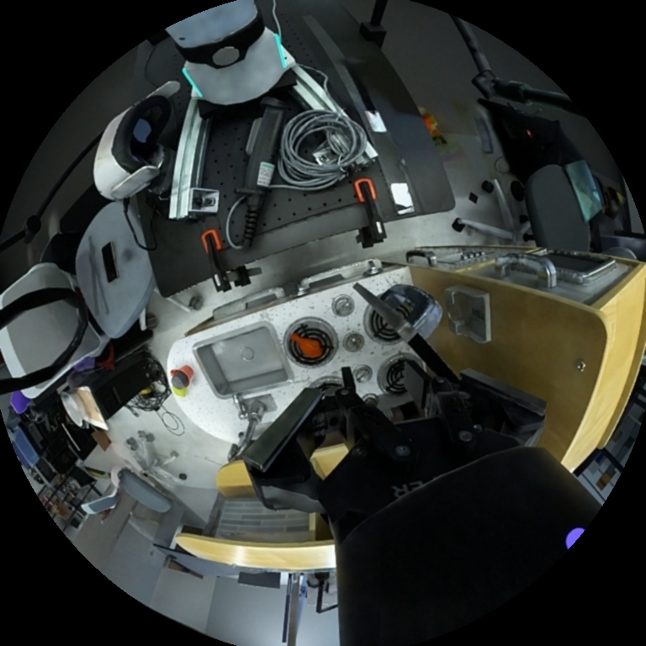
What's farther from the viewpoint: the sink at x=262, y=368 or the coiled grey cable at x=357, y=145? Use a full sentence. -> Comparing the sink at x=262, y=368 with the coiled grey cable at x=357, y=145, the object at greater depth is the sink.
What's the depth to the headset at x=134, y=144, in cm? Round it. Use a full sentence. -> From where the picture was taken, the headset at x=134, y=144 is about 20 cm away.
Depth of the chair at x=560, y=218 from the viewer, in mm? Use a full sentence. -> From the lens, the chair at x=560, y=218 is about 469 mm away.
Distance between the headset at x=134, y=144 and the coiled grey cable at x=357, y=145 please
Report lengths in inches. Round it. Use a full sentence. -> The Euclidean distance from the headset at x=134, y=144 to the coiled grey cable at x=357, y=145 measures 14 in.
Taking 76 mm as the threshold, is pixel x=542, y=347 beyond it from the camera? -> Yes
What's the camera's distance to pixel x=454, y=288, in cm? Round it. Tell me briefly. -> Pixel x=454, y=288 appears at a camera distance of 30 cm.
